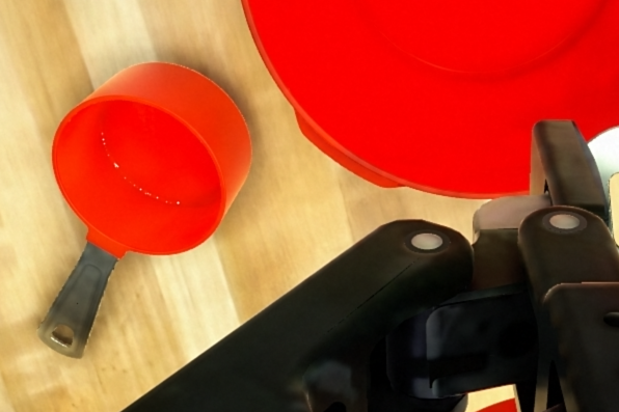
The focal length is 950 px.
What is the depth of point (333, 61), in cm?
30.8
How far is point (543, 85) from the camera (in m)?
0.326
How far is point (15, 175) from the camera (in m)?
0.366
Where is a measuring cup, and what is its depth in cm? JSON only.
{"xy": [163, 173], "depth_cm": 35.7}
